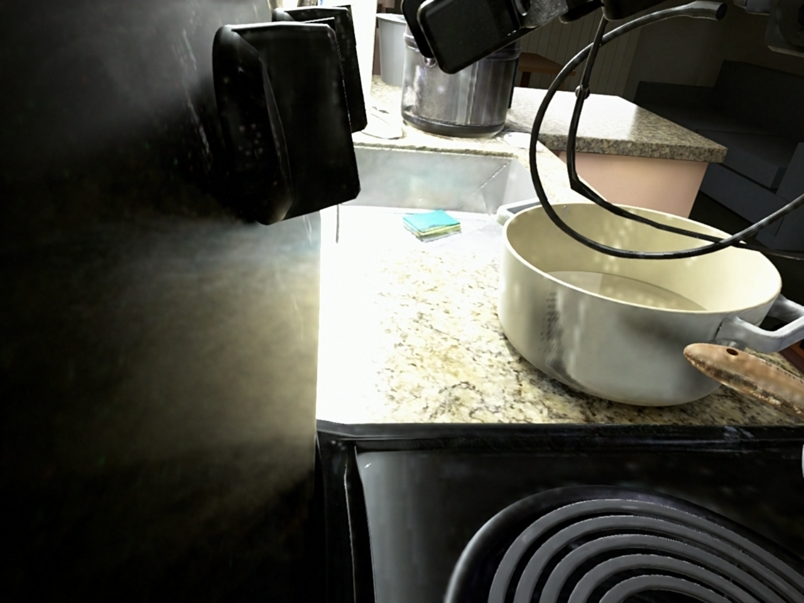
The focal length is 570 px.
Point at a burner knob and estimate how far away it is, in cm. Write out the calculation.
Location: (266, 143)
Endpoints: (270, 22), (299, 216)
Size in the image = √((299 − 270)² + (216 − 22)²) = 196 px
Physical size ≈ 4.2 cm
Depth = focal length × physical size ÷ size in the image = 570 × 4.2 ÷ 196 = 12.2 cm
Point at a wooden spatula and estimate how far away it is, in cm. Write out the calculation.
Location: (744, 377)
Endpoints: (740, 391), (756, 357)
Size in the image = √((756 − 740)² + (391 − 357)²) = 38 px
Physical size ≈ 2.2 cm
Depth = focal length × physical size ÷ size in the image = 570 × 2.2 ÷ 38 = 33.0 cm
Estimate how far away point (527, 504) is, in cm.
32.5
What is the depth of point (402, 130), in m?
1.29
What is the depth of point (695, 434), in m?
0.39
